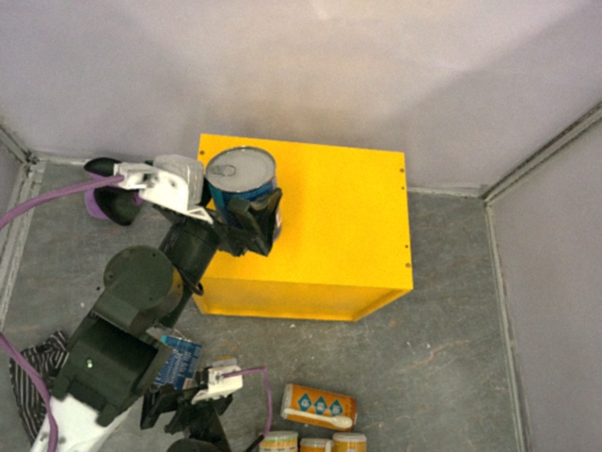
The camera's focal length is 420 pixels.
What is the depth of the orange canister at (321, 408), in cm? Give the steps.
Real size: about 13.5 cm
Endpoints: (290, 402), (356, 415)
Size in pixels = sqrt((356 - 290)^2 + (415 - 402)^2) = 67 px
Distance from the camera = focal length * real size / size in pixels = 420 * 13.5 / 67 = 84.6 cm
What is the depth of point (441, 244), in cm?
107.2
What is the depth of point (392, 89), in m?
0.789
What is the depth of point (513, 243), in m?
1.086
